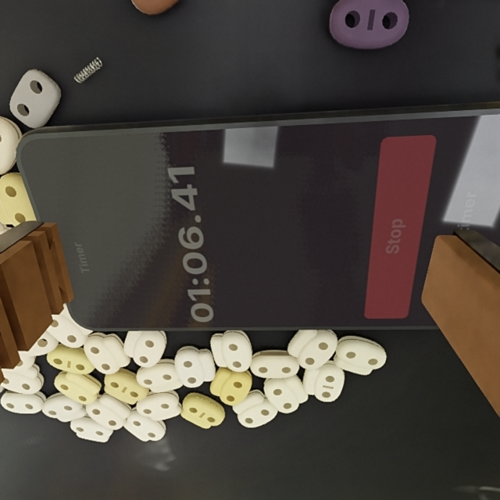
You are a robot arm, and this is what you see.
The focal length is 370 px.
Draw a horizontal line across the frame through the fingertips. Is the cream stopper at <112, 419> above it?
no

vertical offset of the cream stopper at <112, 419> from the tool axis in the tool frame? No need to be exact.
11 cm down

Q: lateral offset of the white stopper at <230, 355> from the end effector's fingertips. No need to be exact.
1 cm left

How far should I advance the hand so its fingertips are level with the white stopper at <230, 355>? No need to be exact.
5 cm

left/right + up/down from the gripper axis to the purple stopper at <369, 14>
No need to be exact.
3 cm right; 5 cm up

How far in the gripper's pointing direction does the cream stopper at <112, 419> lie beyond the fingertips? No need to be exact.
6 cm

